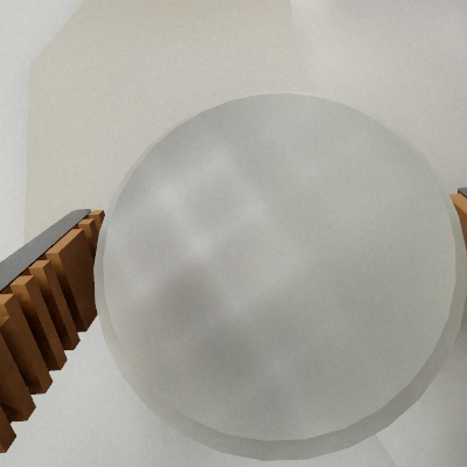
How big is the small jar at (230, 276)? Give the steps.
Real span ≈ 5.6 cm
Edges: (94, 282), (466, 268)
Apparent span = sqrt((466 - 94)^2 + (282 - 268)^2) = 372 px
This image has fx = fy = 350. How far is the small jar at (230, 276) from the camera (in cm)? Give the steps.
Distance from the camera = focal length * real span / apparent span = 350 * 5.6 / 372 = 5.3 cm
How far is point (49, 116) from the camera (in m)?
0.108
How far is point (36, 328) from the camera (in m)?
0.051
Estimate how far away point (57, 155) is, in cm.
10.3
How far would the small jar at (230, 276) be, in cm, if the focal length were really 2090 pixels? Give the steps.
Distance from the camera = focal length * real span / apparent span = 2090 * 5.6 / 372 = 31.5 cm
